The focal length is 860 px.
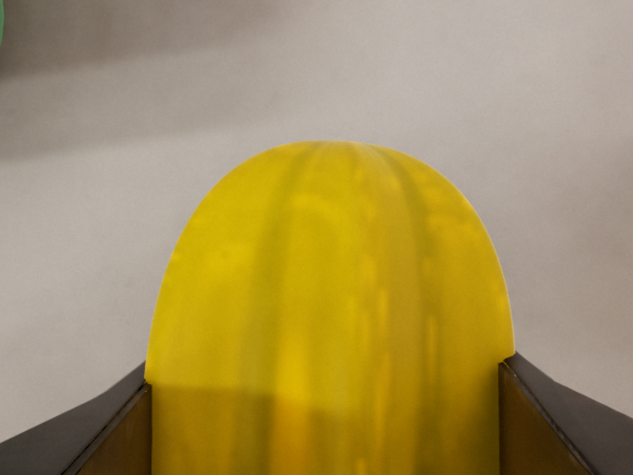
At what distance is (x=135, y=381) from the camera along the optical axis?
137mm

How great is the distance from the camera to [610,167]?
0.846ft

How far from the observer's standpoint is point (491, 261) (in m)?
0.144

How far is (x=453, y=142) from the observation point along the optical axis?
25.3 centimetres

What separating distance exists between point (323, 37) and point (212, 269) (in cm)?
12.8

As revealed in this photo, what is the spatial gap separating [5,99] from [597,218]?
17.6 centimetres

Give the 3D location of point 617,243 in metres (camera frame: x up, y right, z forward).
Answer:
(-0.002, 0.092, 0.262)

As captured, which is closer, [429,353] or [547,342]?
[429,353]

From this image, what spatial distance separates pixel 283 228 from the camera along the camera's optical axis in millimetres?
133

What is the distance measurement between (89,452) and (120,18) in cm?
16.0

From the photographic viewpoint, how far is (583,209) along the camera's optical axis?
259 mm

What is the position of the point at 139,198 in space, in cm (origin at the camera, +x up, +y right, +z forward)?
(1.1, -5.1, 24.8)

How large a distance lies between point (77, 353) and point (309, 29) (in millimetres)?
115

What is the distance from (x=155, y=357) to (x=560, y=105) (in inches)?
6.43

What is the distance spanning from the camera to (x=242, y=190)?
0.453 ft

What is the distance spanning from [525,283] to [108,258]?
0.406 ft

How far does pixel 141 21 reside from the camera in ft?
0.791

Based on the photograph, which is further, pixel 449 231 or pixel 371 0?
pixel 371 0

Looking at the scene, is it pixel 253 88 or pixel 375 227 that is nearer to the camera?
pixel 375 227

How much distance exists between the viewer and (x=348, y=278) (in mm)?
123

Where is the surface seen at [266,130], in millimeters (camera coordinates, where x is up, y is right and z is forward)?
(31, -15, 248)
